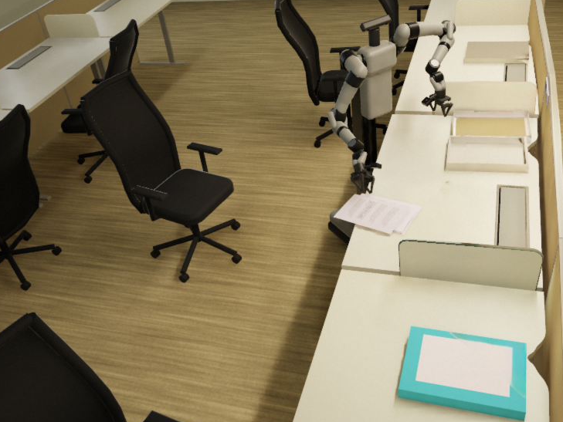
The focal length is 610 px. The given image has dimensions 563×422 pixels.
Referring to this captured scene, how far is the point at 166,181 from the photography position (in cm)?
402.9

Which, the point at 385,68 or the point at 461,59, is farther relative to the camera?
the point at 461,59

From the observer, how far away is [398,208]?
9.452ft

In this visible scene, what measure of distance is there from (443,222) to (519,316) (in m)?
0.618

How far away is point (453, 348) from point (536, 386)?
0.285 m

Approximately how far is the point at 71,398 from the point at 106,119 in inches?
79.12

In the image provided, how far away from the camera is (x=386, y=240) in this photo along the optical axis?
107.75 inches

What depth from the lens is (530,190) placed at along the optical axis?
289.8 cm

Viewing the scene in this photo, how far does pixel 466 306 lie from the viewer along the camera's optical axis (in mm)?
2366

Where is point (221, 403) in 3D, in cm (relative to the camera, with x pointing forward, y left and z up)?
(317.0, 31.2, -99.5)

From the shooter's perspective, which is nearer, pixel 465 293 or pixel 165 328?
pixel 465 293

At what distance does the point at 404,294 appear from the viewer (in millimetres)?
2458

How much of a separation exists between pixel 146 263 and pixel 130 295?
0.313 m

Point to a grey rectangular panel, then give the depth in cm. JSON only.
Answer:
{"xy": [496, 240], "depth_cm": 264.6}

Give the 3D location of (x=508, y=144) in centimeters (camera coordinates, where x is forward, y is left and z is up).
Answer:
(323.6, -119.7, 35.0)

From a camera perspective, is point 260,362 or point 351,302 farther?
point 260,362

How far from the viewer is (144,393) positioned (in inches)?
129.10

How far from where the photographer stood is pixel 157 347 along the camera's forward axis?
139.20 inches
